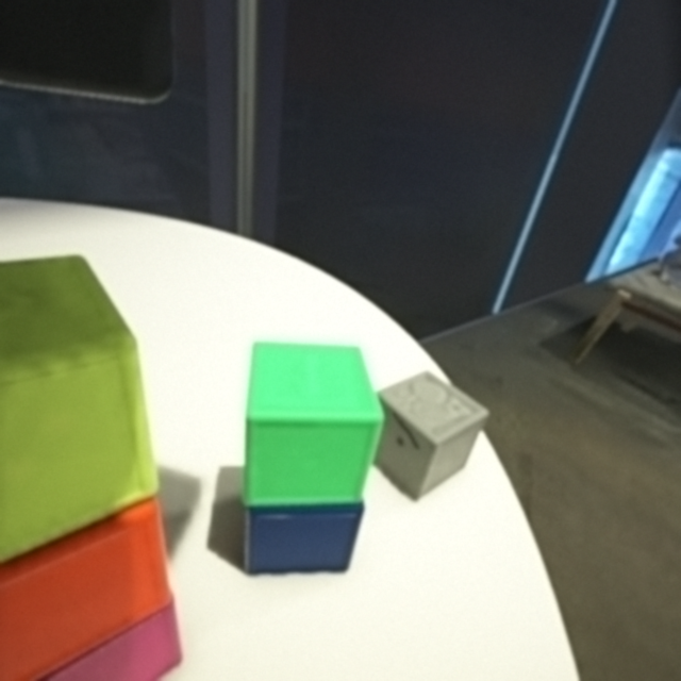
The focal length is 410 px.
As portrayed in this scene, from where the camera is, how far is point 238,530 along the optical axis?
220 mm

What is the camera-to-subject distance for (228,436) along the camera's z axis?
10.86 inches

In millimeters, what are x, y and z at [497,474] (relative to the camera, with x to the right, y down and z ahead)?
(109, 92, 280)

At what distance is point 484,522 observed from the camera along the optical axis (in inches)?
9.66

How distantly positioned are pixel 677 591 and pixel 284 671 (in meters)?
1.278

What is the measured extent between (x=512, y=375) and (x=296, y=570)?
1710mm

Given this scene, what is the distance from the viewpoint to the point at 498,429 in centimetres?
142.0

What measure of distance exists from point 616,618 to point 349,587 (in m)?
1.076

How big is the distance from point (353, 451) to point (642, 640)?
115.1 cm

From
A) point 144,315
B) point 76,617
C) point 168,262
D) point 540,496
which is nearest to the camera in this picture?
point 76,617

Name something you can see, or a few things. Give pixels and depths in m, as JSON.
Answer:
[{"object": "dark blue block", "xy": [309, 532], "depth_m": 0.186}, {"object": "green block", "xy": [326, 451], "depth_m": 0.162}, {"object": "furniture", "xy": [671, 326], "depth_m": 1.565}, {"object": "grey block", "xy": [444, 431], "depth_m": 0.232}]

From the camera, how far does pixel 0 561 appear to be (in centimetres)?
9.2

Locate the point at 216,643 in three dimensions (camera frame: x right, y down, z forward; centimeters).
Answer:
(-5.4, 13.1, 17.5)

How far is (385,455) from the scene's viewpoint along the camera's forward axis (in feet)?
0.860

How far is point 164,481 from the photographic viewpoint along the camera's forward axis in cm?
23.9

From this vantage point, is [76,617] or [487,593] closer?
[76,617]

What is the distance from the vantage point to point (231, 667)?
0.553 ft

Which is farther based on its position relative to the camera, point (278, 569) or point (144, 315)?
point (144, 315)
